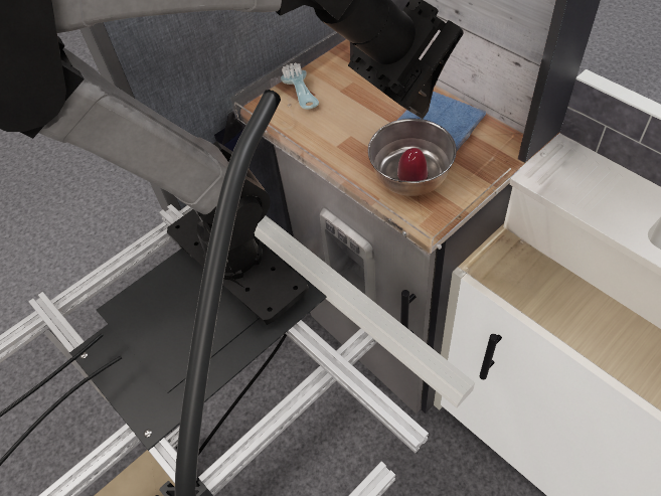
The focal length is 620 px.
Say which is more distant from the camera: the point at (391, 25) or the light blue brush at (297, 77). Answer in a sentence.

Looking at the point at (391, 25) and the light blue brush at (297, 77), the one further back is the light blue brush at (297, 77).

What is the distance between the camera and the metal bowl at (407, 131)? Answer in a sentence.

The depth of the metal bowl at (407, 131) is 85.0 centimetres.

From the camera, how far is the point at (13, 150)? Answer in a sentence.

The point at (13, 150) appears at a camera distance of 183.1 centimetres.

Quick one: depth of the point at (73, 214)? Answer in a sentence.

Looking through the camera, the point at (73, 214) is about 165.9 centimetres away.

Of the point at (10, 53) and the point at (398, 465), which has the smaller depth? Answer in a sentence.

Of the two, the point at (10, 53) and the point at (398, 465), the one nearest the camera is the point at (10, 53).

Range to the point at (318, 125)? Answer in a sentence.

The depth at the point at (318, 125) is 91.2 centimetres.

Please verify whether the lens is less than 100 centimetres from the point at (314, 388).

Yes

